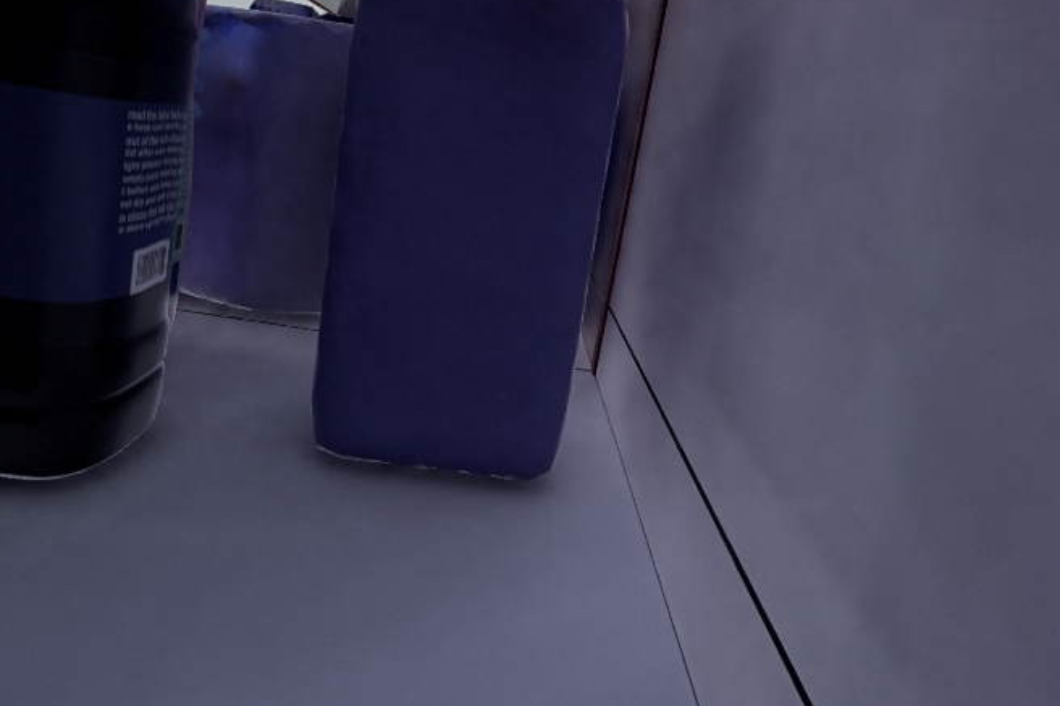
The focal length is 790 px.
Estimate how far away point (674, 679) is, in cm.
19.7
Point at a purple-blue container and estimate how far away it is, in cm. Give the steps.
Position in the image: (496, 58)
Edge pixels: (332, 193), (596, 236)
Apparent size = sqrt((596 - 332)^2 + (236 - 193)^2) = 267 px
Physical size: about 8.8 cm
Distance from the camera = focal length * physical size / apparent size = 790 * 8.8 / 267 = 26.0 cm
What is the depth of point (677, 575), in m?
0.224
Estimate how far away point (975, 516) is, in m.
0.101
